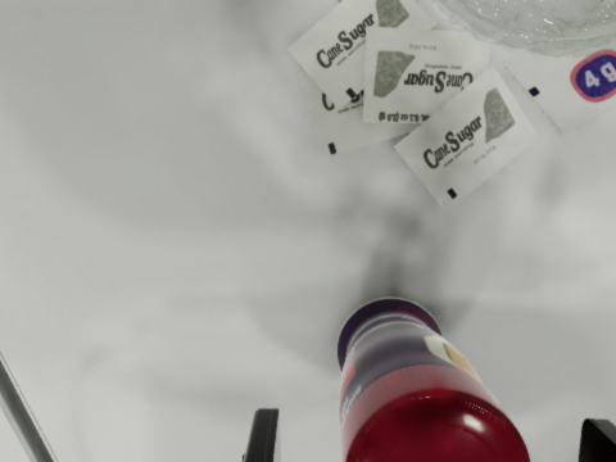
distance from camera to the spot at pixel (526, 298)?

approximately 269 mm

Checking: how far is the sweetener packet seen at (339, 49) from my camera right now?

approximately 256 mm

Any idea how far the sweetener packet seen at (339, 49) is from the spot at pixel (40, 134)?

approximately 140 mm

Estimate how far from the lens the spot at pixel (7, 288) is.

approximately 276 mm

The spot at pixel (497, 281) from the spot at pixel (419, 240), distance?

approximately 41 mm

